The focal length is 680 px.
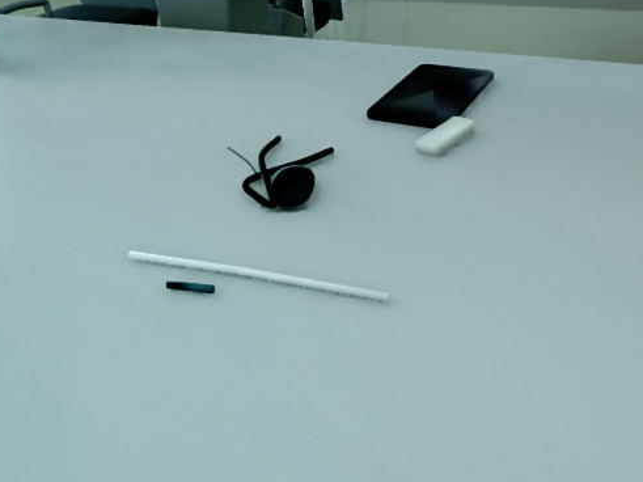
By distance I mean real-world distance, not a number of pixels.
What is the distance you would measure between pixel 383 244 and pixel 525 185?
15.8 centimetres

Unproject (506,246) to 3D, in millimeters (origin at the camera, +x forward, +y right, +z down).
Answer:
(544, 143, 5)

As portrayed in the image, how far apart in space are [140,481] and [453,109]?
1.750 ft

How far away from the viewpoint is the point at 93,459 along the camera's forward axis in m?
0.381

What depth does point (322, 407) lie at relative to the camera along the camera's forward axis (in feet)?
1.338

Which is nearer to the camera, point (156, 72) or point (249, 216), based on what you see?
point (249, 216)

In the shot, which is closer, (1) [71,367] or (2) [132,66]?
(1) [71,367]

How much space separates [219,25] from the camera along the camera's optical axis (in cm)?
126.3

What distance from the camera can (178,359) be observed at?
449 mm

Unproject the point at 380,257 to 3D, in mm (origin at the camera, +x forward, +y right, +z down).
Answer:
(540, 45, 13)

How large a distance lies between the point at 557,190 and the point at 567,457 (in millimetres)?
300

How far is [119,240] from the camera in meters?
0.580

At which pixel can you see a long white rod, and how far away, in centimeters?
(144, 256), 54.7 centimeters

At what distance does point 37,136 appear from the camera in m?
0.784

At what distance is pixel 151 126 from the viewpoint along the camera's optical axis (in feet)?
2.591

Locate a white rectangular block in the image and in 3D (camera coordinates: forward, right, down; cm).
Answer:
(447, 136), at (69.0, 12.3, -10.3)

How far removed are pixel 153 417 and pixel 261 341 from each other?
91mm

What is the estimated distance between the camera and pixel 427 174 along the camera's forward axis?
652 mm

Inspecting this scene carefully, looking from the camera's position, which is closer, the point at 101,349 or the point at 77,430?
the point at 77,430
